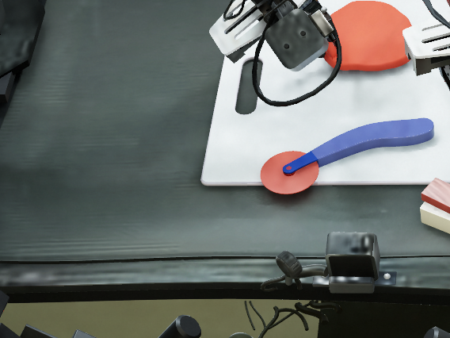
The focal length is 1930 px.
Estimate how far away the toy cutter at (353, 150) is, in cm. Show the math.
True size ≈ 18.2 cm
Edge pixels: (261, 182), (434, 124)
Size in pixels = sqrt((434 - 261)^2 + (182 - 124)^2) = 182 px
Depth = focal length * true size / size in pixels = 1930 * 18.2 / 182 = 193.0 cm
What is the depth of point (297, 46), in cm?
185.4
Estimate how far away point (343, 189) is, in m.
1.908
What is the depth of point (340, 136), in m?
1.934
